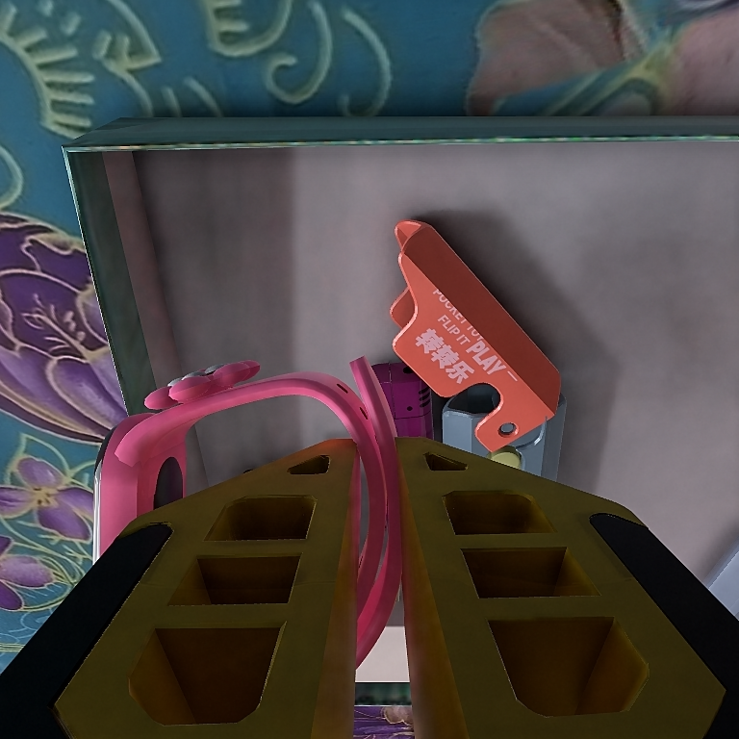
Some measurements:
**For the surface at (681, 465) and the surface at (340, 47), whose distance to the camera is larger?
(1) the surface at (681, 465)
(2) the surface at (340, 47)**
(1)

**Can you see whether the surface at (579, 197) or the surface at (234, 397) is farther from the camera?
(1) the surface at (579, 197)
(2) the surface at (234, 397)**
(1)

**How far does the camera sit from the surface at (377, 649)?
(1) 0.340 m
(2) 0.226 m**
(2)

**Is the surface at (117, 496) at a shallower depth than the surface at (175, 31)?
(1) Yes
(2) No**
(1)

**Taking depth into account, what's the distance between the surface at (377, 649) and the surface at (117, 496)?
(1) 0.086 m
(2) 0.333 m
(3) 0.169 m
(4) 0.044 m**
(3)

